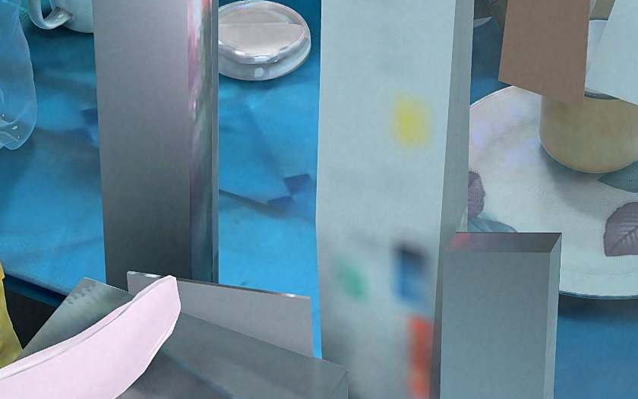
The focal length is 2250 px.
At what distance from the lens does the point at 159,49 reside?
3.666ft

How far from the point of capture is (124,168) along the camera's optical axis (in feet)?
3.881

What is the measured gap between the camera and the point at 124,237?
1217mm

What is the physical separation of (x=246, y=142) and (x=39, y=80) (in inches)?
6.66

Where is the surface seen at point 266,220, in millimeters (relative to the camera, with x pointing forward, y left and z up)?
(1563, 37, -15)

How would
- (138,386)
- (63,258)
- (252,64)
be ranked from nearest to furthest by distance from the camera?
(138,386) → (63,258) → (252,64)

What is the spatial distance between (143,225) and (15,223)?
1.219 ft

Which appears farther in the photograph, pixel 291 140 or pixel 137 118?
pixel 291 140

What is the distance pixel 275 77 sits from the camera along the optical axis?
1681 millimetres

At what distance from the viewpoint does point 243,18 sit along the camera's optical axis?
5.647 ft

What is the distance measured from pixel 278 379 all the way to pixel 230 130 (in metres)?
0.541

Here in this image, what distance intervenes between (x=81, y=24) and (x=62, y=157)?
141 mm

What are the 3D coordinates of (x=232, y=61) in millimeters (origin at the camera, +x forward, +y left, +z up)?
(1674, 65, 103)

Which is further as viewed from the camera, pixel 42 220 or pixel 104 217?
pixel 42 220

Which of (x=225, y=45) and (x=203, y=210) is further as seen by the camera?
(x=225, y=45)

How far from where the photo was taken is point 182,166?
1.163 m

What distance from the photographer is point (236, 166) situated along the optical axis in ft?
5.269

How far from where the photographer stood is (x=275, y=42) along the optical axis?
5.508 ft

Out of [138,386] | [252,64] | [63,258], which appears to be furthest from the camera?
[252,64]

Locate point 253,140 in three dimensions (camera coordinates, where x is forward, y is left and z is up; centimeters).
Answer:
(162.7, 4.8, 4.3)

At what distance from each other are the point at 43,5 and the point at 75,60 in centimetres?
7.4

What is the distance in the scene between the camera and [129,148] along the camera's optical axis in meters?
1.172

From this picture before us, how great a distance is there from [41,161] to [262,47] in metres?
0.189
